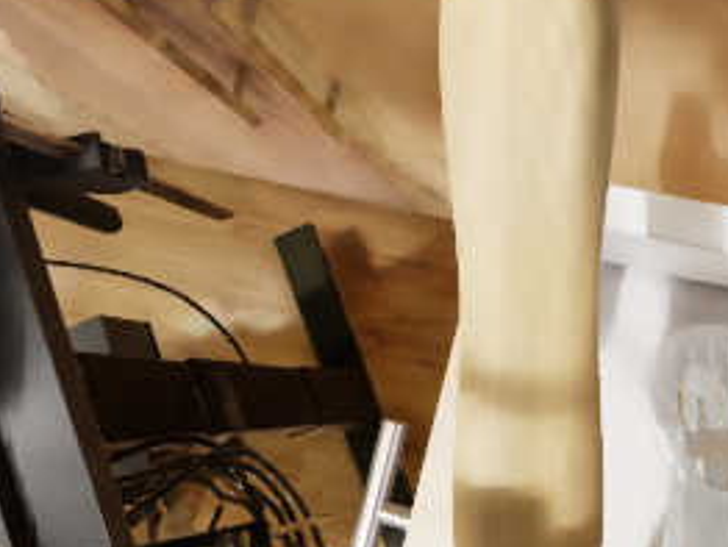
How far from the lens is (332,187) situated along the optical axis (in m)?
0.977

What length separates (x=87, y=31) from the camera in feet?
2.129

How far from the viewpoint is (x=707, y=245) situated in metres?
0.200

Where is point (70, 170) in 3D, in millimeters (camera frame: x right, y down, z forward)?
(-163, -52, 423)

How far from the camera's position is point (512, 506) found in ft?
0.299

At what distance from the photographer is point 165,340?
3.954 ft

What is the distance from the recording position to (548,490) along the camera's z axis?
0.296 feet

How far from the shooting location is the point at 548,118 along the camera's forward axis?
0.103 meters

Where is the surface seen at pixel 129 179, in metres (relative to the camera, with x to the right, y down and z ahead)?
(-0.139, -0.051, 0.444)

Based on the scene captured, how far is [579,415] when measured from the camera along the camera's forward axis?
93 mm

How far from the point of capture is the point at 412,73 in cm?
49.8

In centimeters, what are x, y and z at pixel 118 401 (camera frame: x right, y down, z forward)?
(-16.9, 10.0, 47.8)

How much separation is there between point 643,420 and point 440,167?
0.499m
